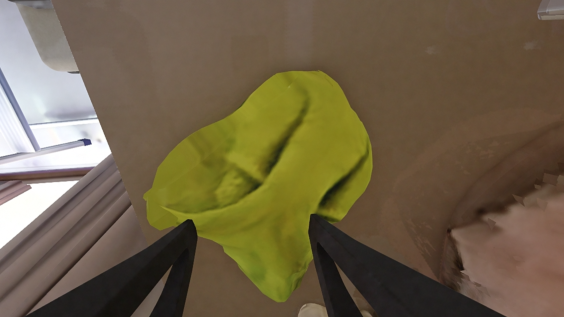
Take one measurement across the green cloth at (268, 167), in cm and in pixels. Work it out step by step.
Real size: about 11.0 cm
Opposite edges: (218, 243), (330, 77)
Size in pixels = sqrt((330 - 218)^2 + (243 - 77)^2) = 200 px
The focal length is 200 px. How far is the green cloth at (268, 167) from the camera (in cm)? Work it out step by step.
Depth = focal length * real size / size in pixels = 200 * 11.0 / 200 = 11.0 cm
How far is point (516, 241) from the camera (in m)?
0.13
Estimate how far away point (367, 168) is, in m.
0.11
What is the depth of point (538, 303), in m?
0.12
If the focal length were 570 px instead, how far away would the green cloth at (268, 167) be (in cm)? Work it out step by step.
Depth = focal length * real size / size in pixels = 570 * 11.0 / 200 = 31.4 cm
